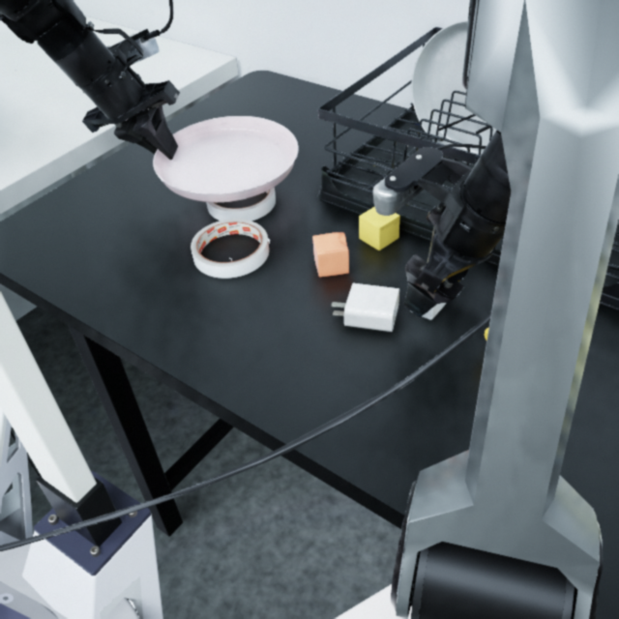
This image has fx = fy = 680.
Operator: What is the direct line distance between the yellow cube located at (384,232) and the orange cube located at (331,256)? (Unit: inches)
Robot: My estimate is 3.1 inches.
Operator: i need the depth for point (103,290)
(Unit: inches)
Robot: That's 31.0 inches.
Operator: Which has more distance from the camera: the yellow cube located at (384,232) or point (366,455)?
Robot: The farther one is the yellow cube located at (384,232).
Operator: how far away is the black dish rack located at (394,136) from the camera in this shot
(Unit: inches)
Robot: Maybe 29.7 inches.
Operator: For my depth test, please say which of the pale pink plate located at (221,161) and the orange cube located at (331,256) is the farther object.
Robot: Farther: the pale pink plate
